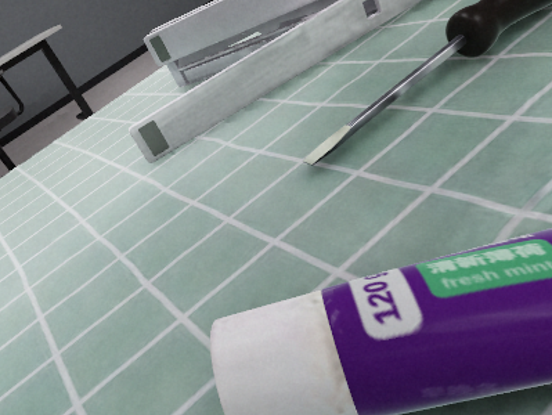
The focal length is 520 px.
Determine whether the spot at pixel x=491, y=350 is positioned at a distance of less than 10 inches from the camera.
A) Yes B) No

A) Yes

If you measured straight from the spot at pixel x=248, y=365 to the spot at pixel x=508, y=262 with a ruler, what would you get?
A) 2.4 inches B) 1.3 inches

A) 2.4 inches

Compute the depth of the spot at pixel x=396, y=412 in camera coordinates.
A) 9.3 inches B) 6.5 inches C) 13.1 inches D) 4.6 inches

D) 4.6 inches

